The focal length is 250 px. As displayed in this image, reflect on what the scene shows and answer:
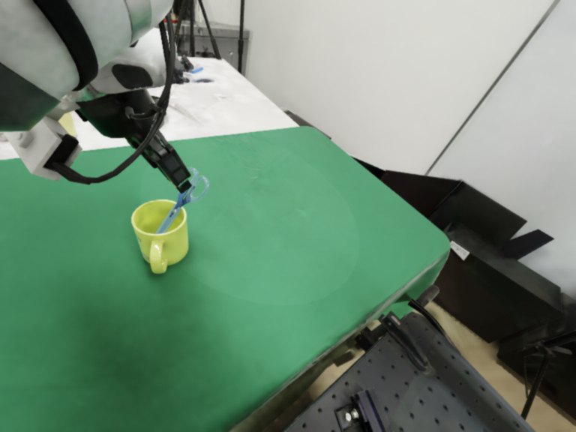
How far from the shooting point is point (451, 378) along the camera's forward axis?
0.441m

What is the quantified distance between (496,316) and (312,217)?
1262mm

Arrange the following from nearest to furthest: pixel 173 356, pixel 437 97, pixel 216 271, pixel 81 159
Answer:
pixel 173 356
pixel 216 271
pixel 81 159
pixel 437 97

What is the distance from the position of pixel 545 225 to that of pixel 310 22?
68.49 inches

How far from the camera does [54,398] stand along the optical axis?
1.026 ft

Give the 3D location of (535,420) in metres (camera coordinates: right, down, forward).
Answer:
(1.137, 0.940, 1.143)

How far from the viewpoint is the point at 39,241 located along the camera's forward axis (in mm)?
448

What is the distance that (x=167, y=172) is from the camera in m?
0.318

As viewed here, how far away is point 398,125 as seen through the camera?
4.842 feet

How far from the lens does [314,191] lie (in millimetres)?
738

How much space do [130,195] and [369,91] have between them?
1458 millimetres

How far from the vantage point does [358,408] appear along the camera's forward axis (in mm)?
358

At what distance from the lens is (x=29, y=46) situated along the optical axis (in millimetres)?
118

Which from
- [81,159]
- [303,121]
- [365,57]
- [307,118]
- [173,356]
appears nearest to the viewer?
[173,356]

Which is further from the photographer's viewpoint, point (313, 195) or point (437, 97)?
point (437, 97)

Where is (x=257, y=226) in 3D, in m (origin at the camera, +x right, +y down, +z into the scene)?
(-0.073, 0.024, 0.594)

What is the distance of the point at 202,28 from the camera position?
1663 mm

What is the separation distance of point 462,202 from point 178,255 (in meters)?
1.452

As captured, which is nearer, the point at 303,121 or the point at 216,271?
the point at 216,271

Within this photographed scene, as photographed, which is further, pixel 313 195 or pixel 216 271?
pixel 313 195

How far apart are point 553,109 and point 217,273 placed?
1466mm

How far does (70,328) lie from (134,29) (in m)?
0.417

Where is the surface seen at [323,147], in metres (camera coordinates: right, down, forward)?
(0.135, -0.261, 0.944)
